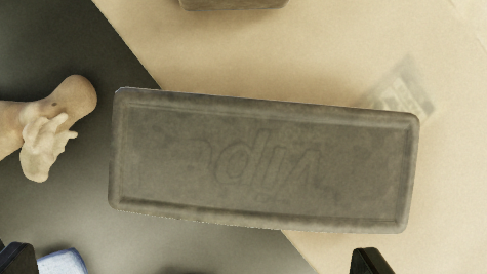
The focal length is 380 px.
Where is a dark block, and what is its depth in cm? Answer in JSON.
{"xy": [264, 139], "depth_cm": 14.1}
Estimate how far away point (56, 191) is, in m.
0.428
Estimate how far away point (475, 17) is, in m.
0.172
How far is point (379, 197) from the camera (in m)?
0.137
